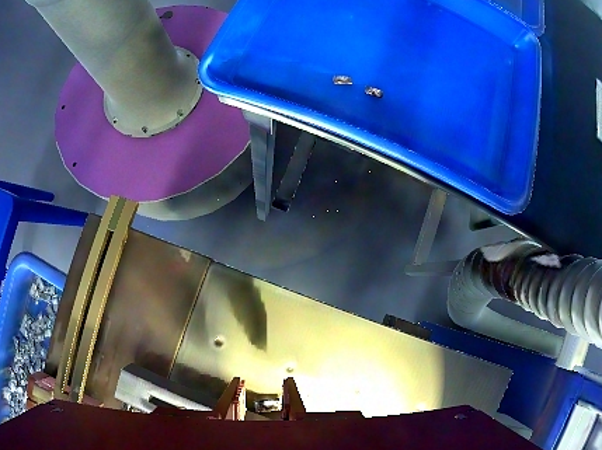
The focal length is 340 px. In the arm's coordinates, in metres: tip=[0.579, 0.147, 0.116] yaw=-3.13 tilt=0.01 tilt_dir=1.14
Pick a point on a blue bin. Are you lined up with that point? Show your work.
Blue bin: at (4, 334)
Going straight down, the gripper lands at: (265, 383)
Gap right in the image: about -0.276 m
Gap up in the image: about 0.005 m
Image right, in the arm's axes = (cos(yaw), sin(yaw)) = (cos(-3.13), sin(-3.13)) = (-1.000, -0.012)
Image up, in the arm's axes = (-sin(yaw), cos(yaw)) = (0.012, -1.000)
Move = gap right * image right + gap up * image up = -0.276 * (-1.000, -0.012) + 0.005 * (0.012, -1.000) = (0.276, -0.002) m
Target = tip + move = (0.579, 0.147) + (0.276, -0.002) = (0.855, 0.145) m
Distance to move = sqrt(0.276^2 + (-0.002)^2) = 0.276 m
Lined up (within 0.02 m)? 0.276 >= 0.02, so no
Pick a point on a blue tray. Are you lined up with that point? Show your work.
Blue tray: at (444, 67)
Going straight down, the gripper lands at: (265, 383)
Gap right in the image: about 0.184 m
Gap up in the image: about 0.285 m
Image right, in the arm's axes = (cos(yaw), sin(yaw)) = (cos(-3.13), sin(-3.13)) = (-1.000, -0.012)
Image up, in the arm's axes = (-sin(yaw), cos(yaw)) = (0.012, -1.000)
Move = gap right * image right + gap up * image up = 0.184 * (-1.000, -0.012) + 0.285 * (0.012, -1.000) = (-0.181, -0.287) m
Target = tip + move = (0.579, 0.147) + (-0.181, -0.287) = (0.398, -0.140) m
Distance to move = sqrt((-0.181)^2 + (-0.287)^2) = 0.339 m
Lined up (within 0.02 m)? 0.339 >= 0.02, so no
